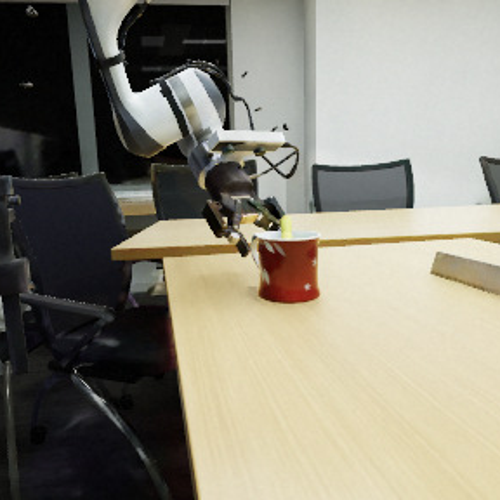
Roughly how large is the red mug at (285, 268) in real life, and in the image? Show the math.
Actual size ≈ 8.9 cm
Edge pixels: (285, 239), (285, 303)
Size in pixels = 303 - 239 = 64 px
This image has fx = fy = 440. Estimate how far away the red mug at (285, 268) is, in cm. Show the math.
Distance from the camera = focal length × actual size / size in pixels = 440 × 8.9 / 64 = 61.2 cm
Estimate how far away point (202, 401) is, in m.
0.36
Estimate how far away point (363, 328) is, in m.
0.51
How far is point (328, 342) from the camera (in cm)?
47.2
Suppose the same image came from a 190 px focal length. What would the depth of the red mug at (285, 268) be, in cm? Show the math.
Distance from the camera = focal length × actual size / size in pixels = 190 × 8.9 / 64 = 26.4 cm
